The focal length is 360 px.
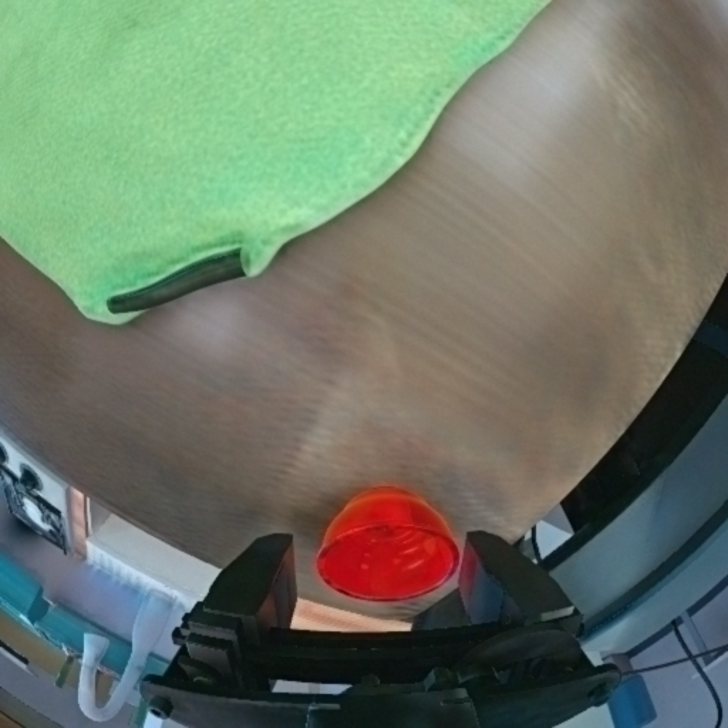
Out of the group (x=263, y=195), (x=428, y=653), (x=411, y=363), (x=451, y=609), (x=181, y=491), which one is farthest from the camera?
(x=451, y=609)

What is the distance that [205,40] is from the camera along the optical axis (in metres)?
0.066

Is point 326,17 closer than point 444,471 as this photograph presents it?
Yes

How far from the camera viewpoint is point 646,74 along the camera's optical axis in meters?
0.065

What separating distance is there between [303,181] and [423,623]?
21.6 cm

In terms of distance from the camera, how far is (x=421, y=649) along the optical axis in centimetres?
6.2

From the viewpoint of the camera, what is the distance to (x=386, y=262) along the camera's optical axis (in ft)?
0.314

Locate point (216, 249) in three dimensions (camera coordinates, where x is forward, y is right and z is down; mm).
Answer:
(90, -40, -31)

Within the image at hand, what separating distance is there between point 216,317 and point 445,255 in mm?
68

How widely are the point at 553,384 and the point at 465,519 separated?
2.60 inches

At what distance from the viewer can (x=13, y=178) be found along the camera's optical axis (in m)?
0.076

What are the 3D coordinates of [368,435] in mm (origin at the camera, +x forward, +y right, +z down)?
(118, 2, 24)

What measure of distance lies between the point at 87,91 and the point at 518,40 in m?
0.131

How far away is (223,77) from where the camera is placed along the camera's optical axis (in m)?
0.072

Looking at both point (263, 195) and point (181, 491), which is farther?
point (181, 491)

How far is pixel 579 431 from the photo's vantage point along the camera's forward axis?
11.9 centimetres

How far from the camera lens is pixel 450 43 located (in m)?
0.068
